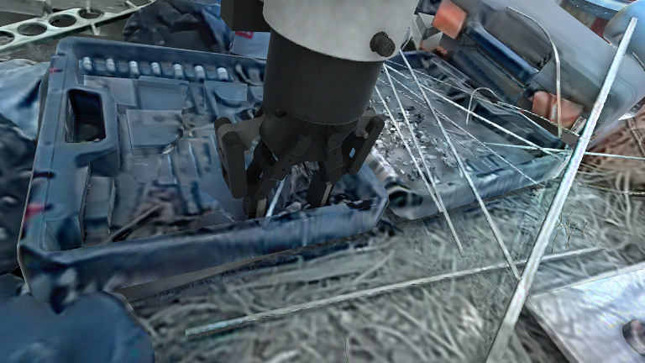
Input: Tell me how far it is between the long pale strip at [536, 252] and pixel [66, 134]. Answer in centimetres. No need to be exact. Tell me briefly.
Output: Close to 43 centimetres.
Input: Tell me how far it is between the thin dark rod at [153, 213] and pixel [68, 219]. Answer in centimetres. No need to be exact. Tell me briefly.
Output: Close to 6 centimetres.
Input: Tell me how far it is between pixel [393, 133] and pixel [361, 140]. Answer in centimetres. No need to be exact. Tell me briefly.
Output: Close to 20 centimetres.
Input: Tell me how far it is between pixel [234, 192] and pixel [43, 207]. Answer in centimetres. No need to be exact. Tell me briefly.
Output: Close to 12 centimetres.
